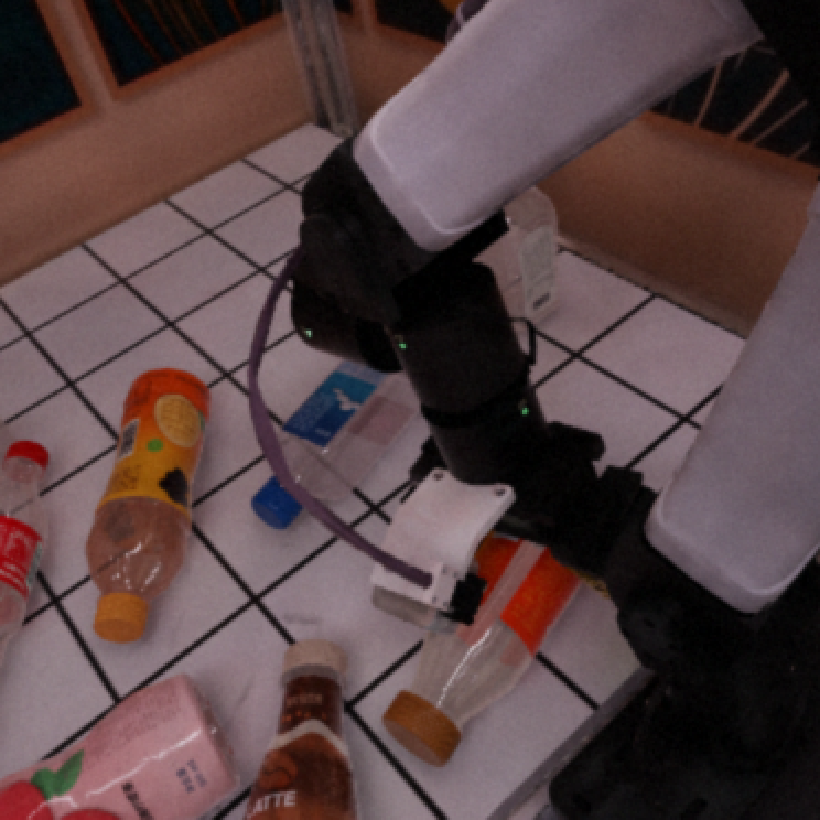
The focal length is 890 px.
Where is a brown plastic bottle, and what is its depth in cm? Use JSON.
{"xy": [316, 790], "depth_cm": 42.6}
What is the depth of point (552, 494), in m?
0.441
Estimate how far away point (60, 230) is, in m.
0.952
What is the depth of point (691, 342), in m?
0.672
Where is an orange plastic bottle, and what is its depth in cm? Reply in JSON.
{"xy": [139, 481], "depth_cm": 58.4}
